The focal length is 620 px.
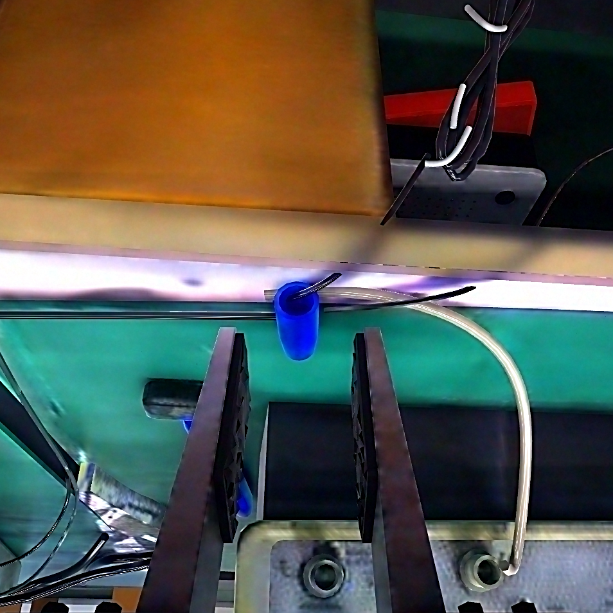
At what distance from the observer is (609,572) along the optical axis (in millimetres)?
202

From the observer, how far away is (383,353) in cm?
14.6

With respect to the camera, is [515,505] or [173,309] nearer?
[173,309]

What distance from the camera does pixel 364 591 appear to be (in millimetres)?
195

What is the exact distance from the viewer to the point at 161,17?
0.20m

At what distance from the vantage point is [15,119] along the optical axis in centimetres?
17.4

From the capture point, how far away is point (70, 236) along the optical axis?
0.15 meters

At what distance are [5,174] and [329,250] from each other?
8.8 cm

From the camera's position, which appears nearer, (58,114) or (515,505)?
(58,114)

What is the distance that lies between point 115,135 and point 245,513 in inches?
9.12

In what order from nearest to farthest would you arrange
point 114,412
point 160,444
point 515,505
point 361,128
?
point 361,128
point 515,505
point 114,412
point 160,444

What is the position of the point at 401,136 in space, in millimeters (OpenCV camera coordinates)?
(48, -86, 314)

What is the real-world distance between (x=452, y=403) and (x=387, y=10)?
0.18 meters

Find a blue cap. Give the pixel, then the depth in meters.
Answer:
(300, 325), 0.153 meters

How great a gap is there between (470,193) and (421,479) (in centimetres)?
16.2

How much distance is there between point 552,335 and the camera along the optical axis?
0.591ft

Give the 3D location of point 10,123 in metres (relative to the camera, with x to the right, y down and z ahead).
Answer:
(-0.082, -0.051, 0.173)

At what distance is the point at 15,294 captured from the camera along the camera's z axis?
6.45 inches
